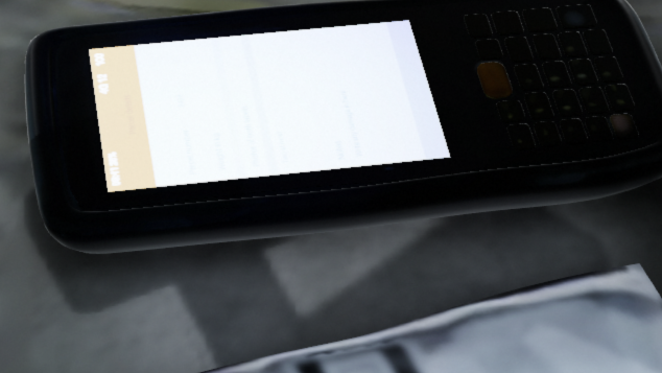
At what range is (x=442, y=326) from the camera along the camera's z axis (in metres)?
0.451

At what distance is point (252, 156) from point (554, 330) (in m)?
0.088

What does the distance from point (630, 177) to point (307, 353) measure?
0.328ft

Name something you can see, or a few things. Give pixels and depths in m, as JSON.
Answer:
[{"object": "black handheld scanner", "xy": [325, 113], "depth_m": 0.488}]

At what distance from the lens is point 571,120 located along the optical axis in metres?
0.490

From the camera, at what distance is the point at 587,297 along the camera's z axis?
461mm

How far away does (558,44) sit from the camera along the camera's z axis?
0.510 m

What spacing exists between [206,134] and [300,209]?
34 millimetres

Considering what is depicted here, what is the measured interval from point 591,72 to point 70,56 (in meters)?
0.137

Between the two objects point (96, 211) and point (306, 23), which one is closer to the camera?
point (96, 211)

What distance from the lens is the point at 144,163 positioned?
0.473 metres

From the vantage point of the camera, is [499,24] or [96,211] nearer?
[96,211]

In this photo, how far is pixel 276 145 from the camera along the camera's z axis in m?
0.479

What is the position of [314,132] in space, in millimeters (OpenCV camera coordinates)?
(-4, -14, 483)

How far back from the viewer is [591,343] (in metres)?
0.449

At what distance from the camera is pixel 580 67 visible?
503mm

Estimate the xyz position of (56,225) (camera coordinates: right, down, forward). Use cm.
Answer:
(-6.6, 0.9, 46.0)
